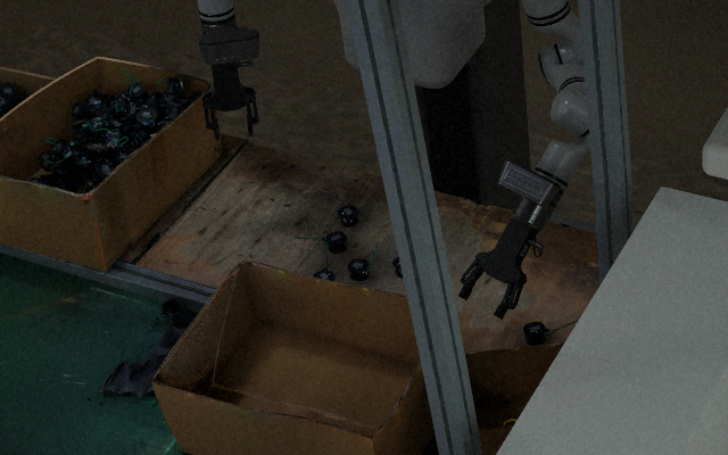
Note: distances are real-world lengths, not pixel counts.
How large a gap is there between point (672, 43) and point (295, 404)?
7.485 ft

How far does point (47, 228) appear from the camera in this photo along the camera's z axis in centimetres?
349.3

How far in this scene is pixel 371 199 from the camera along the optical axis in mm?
3599

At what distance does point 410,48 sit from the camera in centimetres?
343.0

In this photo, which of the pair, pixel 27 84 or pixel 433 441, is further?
pixel 27 84

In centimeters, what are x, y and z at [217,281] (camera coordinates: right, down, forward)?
(-24.8, 9.2, 347.7)

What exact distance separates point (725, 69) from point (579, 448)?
2.799 meters

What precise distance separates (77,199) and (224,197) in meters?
0.341

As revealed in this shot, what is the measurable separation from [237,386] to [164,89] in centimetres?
70.7

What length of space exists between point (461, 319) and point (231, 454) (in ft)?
1.524

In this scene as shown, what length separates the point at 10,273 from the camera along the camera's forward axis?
11.695 ft

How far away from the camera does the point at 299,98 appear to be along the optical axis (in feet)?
16.929

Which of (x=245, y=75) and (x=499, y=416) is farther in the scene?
(x=245, y=75)

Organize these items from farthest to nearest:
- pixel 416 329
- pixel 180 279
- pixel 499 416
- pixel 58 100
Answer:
pixel 58 100 → pixel 180 279 → pixel 499 416 → pixel 416 329

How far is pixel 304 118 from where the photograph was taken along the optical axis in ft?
16.708

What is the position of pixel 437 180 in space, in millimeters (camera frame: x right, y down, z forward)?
(139, -89, 3867)

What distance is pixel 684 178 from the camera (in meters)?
4.760

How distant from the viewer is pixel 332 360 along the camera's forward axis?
326.5 centimetres

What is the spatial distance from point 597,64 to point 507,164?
0.480m

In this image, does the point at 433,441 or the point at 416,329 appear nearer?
the point at 416,329

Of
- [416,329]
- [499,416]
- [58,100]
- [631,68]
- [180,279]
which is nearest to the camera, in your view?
[416,329]

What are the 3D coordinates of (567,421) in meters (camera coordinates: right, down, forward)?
(0.243, 0.232, 2.449)

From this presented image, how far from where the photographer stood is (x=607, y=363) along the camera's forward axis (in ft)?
8.256
